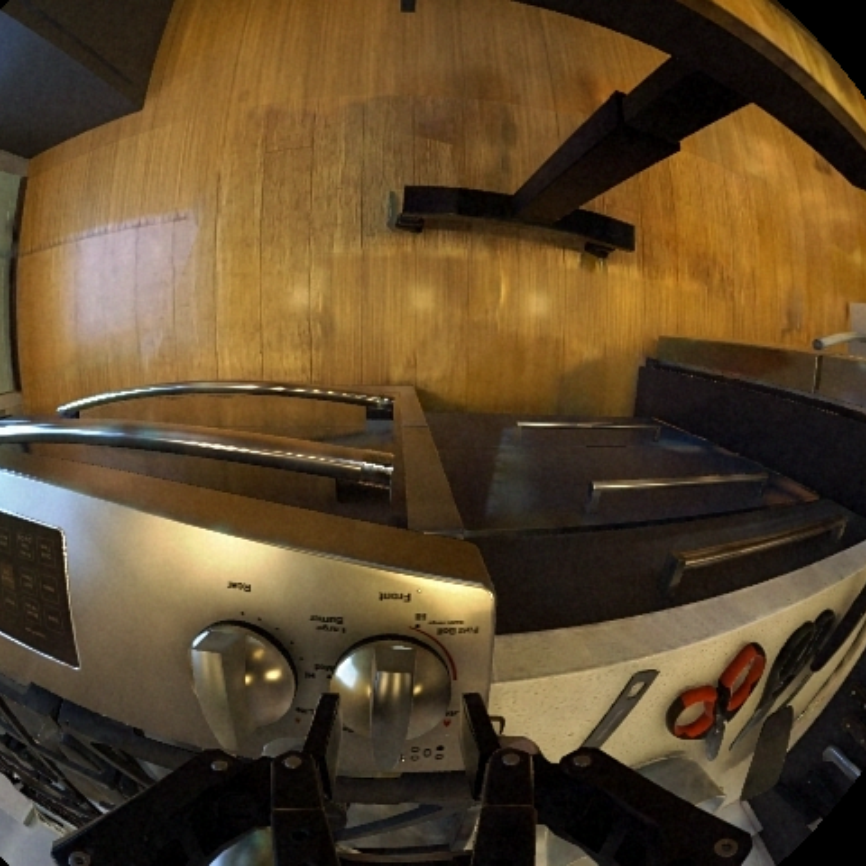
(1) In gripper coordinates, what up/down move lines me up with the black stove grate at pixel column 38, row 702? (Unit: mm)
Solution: Down 81 mm
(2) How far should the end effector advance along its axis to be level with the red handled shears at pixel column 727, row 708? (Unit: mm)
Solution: About 69 mm
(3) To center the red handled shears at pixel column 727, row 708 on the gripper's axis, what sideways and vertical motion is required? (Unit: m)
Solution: Right 0.259 m; down 0.107 m
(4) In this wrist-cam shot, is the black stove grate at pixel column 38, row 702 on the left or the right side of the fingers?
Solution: Left
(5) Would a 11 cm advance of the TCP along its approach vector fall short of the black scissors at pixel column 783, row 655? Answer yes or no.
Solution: No
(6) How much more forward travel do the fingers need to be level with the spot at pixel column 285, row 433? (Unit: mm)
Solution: About 381 mm
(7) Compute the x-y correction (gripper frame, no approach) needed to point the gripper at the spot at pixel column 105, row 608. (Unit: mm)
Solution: Left 155 mm; up 12 mm
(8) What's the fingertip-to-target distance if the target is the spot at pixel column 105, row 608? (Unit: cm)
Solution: About 16.0 cm
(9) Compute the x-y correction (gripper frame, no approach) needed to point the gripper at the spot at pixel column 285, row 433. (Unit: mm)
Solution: Left 144 mm; up 138 mm
